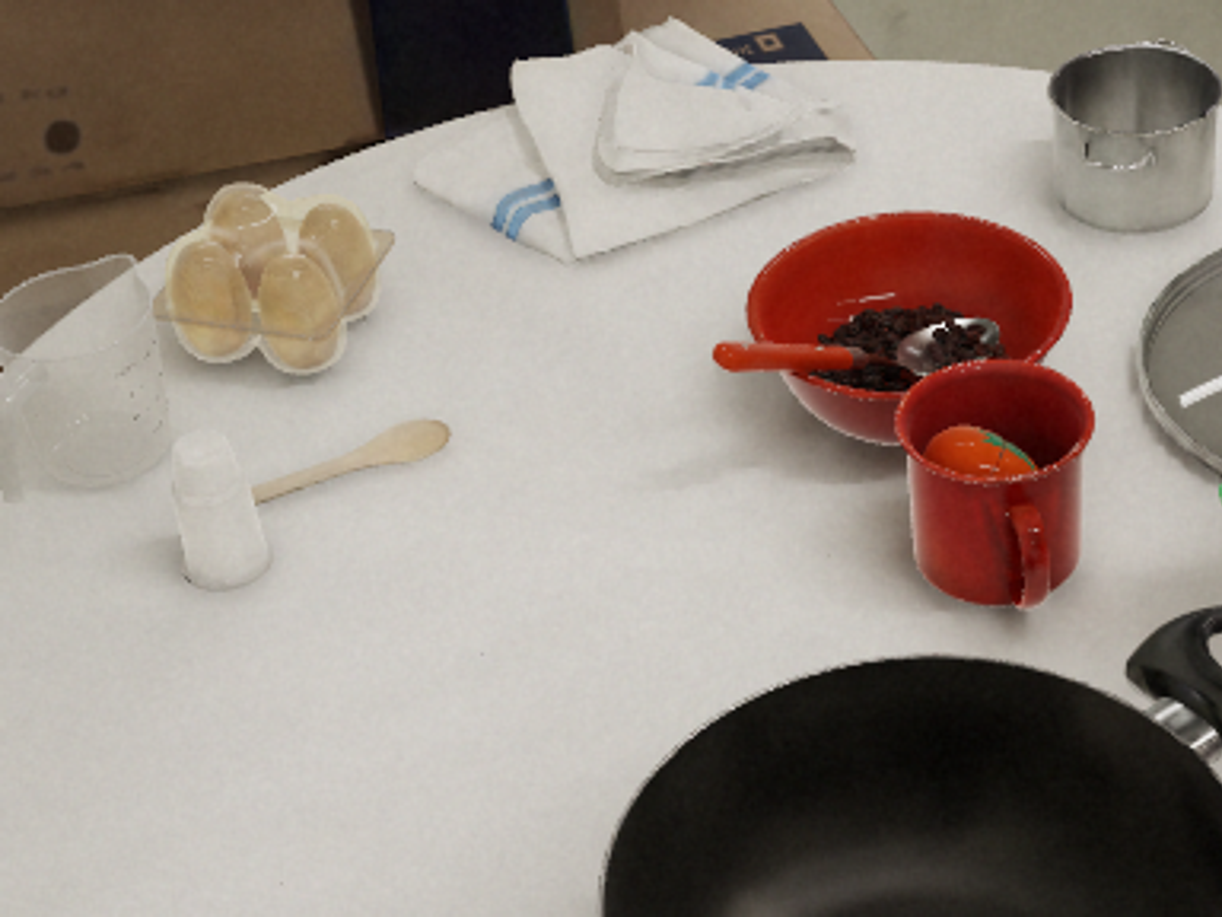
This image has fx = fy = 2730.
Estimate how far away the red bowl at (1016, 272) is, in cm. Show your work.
Real size: about 15.8 cm
Opposite edges: (761, 270), (1071, 292)
Apparent size = sqrt((1071 - 761)^2 + (292 - 270)^2) = 311 px
Distance from the camera = focal length * real size / apparent size = 2730 * 15.8 / 311 = 138.7 cm
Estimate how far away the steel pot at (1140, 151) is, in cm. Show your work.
Real size: about 8.7 cm
Opposite edges: (1054, 138), (1214, 138)
Apparent size = 1214 - 1054 = 160 px
Distance from the camera = focal length * real size / apparent size = 2730 * 8.7 / 160 = 148.4 cm
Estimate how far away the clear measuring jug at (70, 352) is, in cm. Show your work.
Real size: about 11.0 cm
Opposite edges: (58, 271), (90, 486)
Apparent size = sqrt((90 - 58)^2 + (486 - 271)^2) = 217 px
Distance from the camera = focal length * real size / apparent size = 2730 * 11.0 / 217 = 138.4 cm
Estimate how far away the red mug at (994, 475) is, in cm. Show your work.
Real size: about 11.4 cm
Opposite edges: (994, 360), (994, 604)
Apparent size = 604 - 360 = 244 px
Distance from the camera = focal length * real size / apparent size = 2730 * 11.4 / 244 = 127.5 cm
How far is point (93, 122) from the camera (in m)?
1.926
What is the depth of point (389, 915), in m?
1.132
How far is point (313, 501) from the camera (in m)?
1.352
